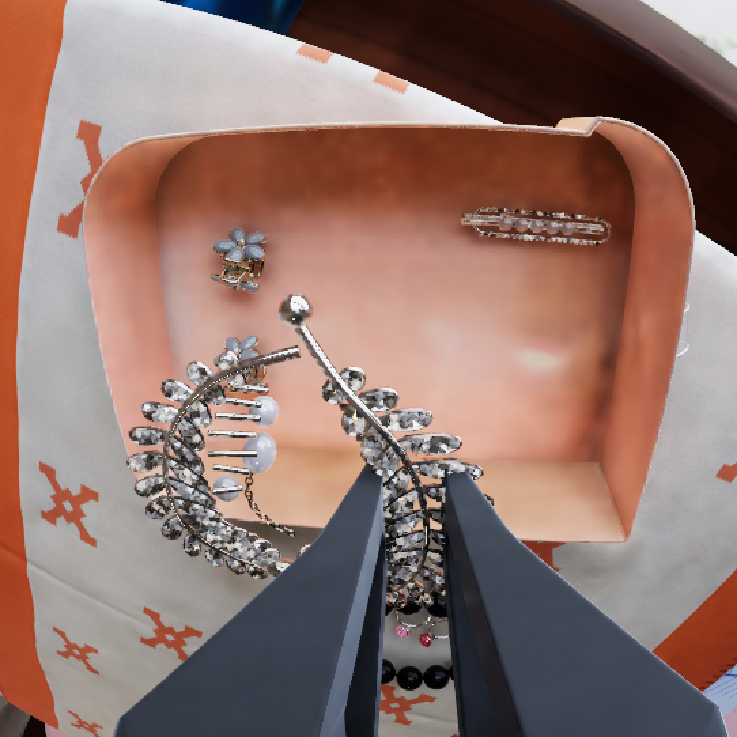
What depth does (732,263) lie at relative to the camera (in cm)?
16.8

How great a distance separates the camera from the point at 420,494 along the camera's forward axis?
9.7cm

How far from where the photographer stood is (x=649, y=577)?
0.236 m

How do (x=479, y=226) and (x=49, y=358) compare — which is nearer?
(x=479, y=226)

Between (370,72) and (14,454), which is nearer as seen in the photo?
(370,72)

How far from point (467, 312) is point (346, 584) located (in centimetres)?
13.9

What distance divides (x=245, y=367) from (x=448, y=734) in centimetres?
35.6

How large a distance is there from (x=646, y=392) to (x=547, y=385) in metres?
0.046

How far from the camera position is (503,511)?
183mm

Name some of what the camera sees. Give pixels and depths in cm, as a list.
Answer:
- black bead bracelet [438, 676]: 26.9 cm
- hair pin [539, 226]: 16.4 cm

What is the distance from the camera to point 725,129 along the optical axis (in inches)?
29.06

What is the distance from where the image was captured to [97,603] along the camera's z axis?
0.306 metres

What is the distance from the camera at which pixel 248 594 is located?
274mm

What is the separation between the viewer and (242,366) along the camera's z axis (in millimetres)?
93

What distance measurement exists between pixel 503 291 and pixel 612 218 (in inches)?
1.83

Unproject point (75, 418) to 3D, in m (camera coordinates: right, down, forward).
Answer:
(-0.144, 0.025, 0.238)

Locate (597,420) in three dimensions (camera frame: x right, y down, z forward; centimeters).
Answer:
(9.0, 2.1, 20.0)

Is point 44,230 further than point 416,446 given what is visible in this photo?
Yes
